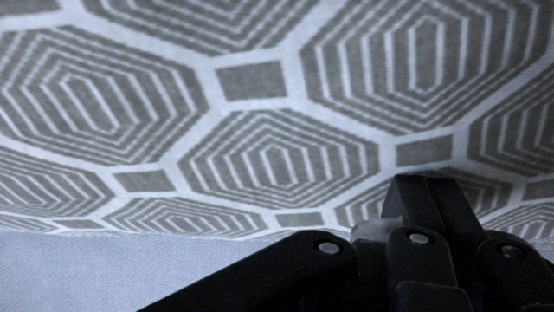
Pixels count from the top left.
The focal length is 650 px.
From the camera, how far is pixel (27, 10) (m)?
approx. 0.108m
From the camera, how far is pixel (104, 16) (m)?
approx. 0.110m
From the camera, how far is pixel (270, 55) (m)?
approx. 0.121m
